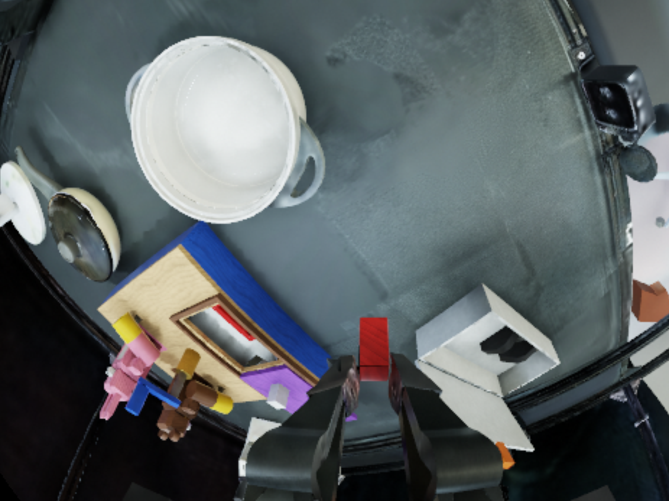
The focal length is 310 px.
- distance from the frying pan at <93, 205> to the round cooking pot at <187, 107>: 155 mm
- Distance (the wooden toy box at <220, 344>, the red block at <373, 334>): 266 mm
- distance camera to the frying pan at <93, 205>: 218 mm
